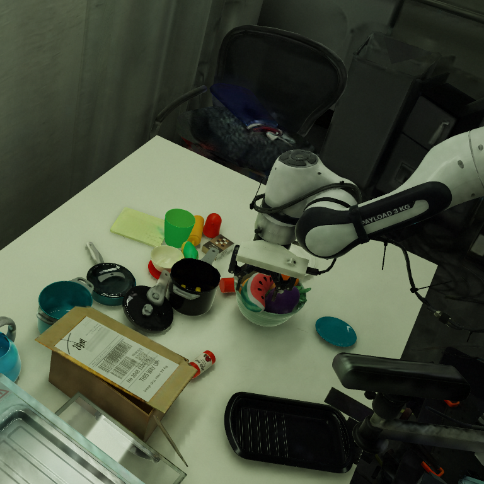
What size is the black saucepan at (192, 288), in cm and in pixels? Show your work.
Real span: about 13.6 cm
Endpoints: (188, 315), (197, 259)
Apparent span = sqrt((197 - 188)^2 + (315 - 259)^2) = 57 px
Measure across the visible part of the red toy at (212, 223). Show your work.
Real span: about 6.5 cm
Endpoints: (209, 237), (215, 213)
Apparent span = sqrt((215 - 209)^2 + (237 - 213)^2) = 25 px
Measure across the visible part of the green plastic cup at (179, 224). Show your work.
Real span: about 9.9 cm
Endpoints: (179, 208), (179, 247)
Apparent span = 247 - 208 = 39 px
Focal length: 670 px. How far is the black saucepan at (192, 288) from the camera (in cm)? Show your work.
Depth = focal length * real span / apparent span = 670 * 13.6 / 57 = 159.9 cm
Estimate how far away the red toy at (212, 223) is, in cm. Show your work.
Depth = focal length * real span / apparent span = 670 * 6.5 / 25 = 174.2 cm
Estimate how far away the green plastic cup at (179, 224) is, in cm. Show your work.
Depth = focal length * real span / apparent span = 670 * 9.9 / 39 = 170.1 cm
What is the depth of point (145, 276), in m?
1.61
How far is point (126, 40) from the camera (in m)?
2.24
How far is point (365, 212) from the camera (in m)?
1.12
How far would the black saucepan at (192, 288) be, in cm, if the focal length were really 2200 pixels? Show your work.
Depth = focal length * real span / apparent span = 2200 * 13.6 / 57 = 524.9 cm
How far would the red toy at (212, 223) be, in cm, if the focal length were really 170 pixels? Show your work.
Depth = focal length * real span / apparent span = 170 * 6.5 / 25 = 44.2 cm
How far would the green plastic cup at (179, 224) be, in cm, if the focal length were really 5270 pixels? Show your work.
Depth = focal length * real span / apparent span = 5270 * 9.9 / 39 = 1337.8 cm
